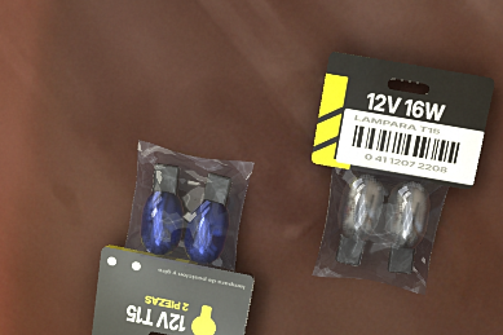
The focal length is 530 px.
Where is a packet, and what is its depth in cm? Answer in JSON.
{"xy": [400, 142], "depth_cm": 18.6}
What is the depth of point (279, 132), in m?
0.20
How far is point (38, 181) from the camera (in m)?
0.20
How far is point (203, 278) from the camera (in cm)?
19.7
